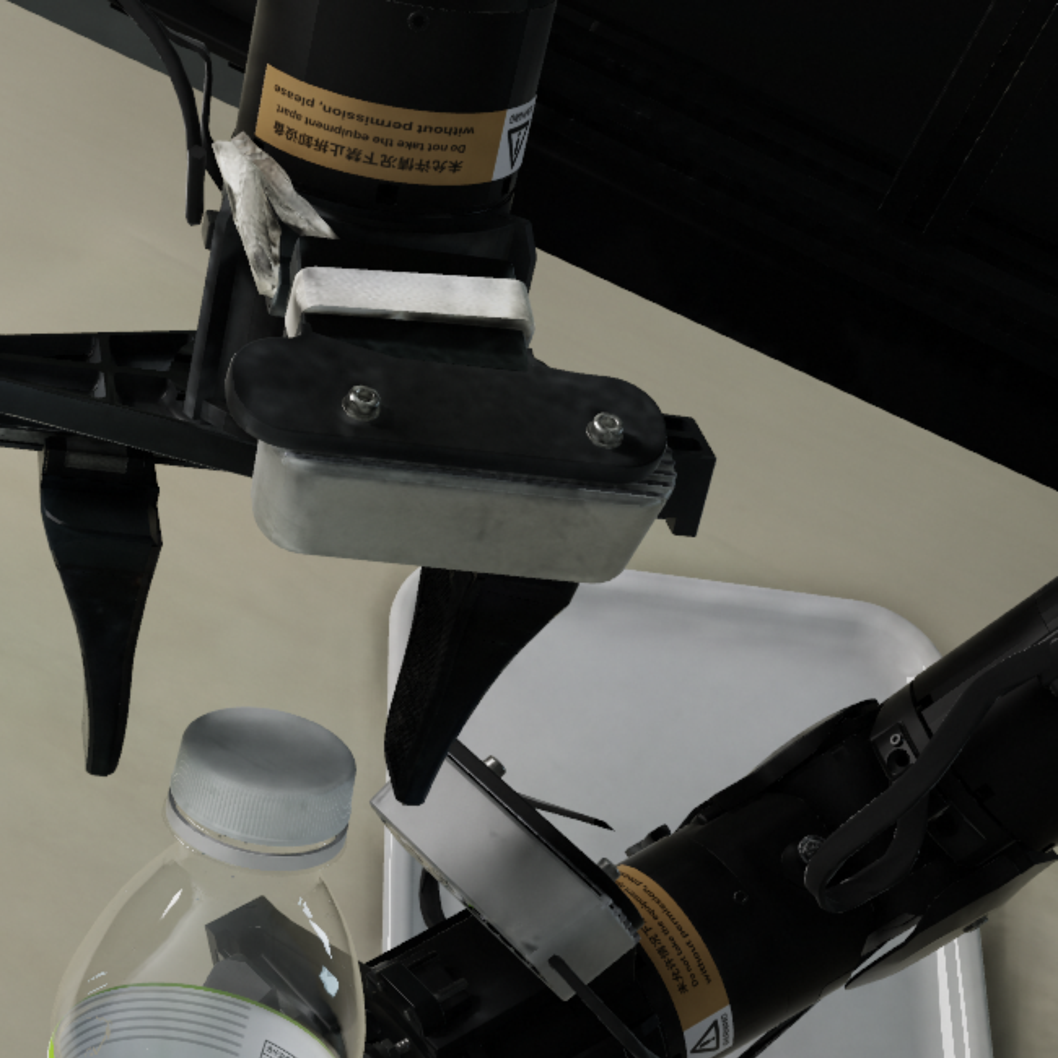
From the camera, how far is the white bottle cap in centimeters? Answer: Roughly 60.5 cm from the viewpoint.
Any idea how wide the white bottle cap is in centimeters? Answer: Best guess: 3.9 cm.
